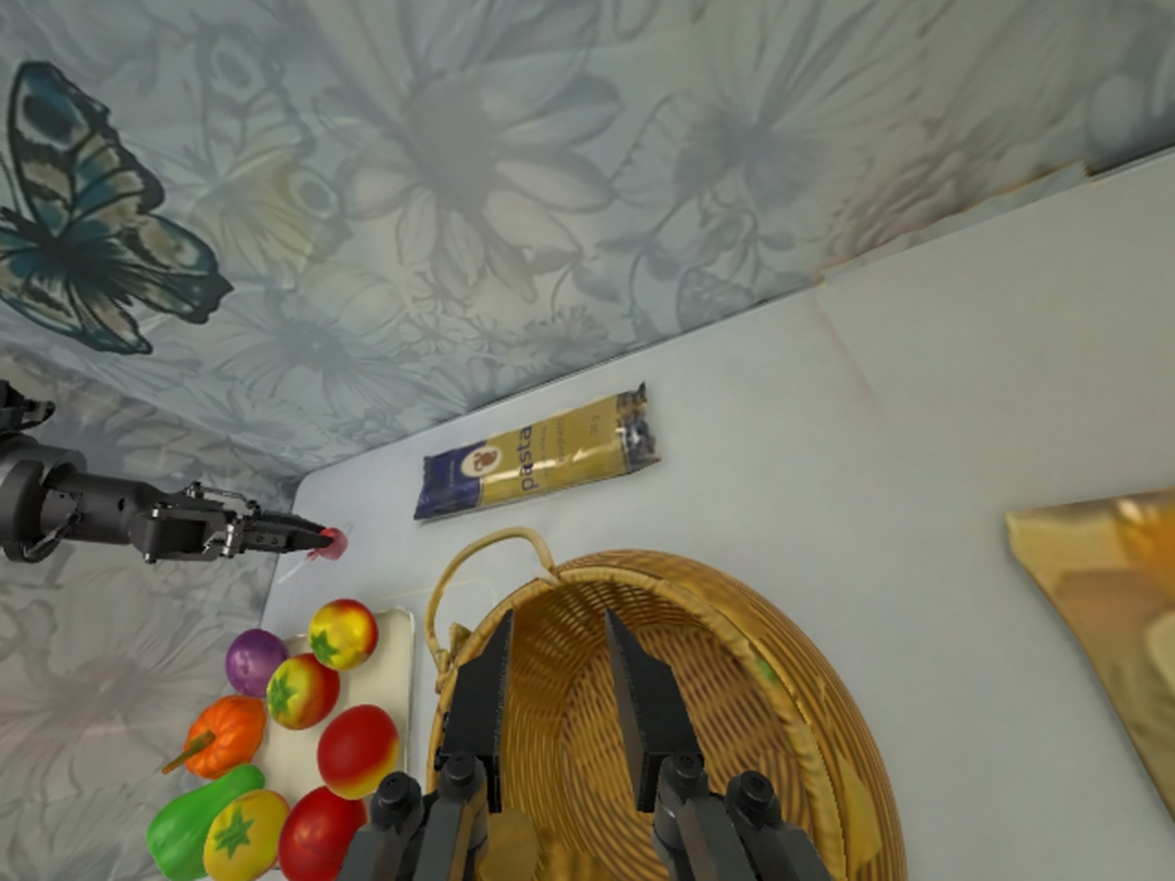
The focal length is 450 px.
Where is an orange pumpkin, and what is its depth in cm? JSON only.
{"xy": [210, 756], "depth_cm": 48.4}
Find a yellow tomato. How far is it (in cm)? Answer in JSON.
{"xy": [330, 635], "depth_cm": 44.7}
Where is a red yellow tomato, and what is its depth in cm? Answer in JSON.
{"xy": [346, 753], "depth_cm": 37.3}
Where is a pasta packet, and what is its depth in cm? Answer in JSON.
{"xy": [539, 449], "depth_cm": 45.6}
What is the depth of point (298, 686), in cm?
45.0
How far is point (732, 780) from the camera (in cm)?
9.3
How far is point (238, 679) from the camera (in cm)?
51.2
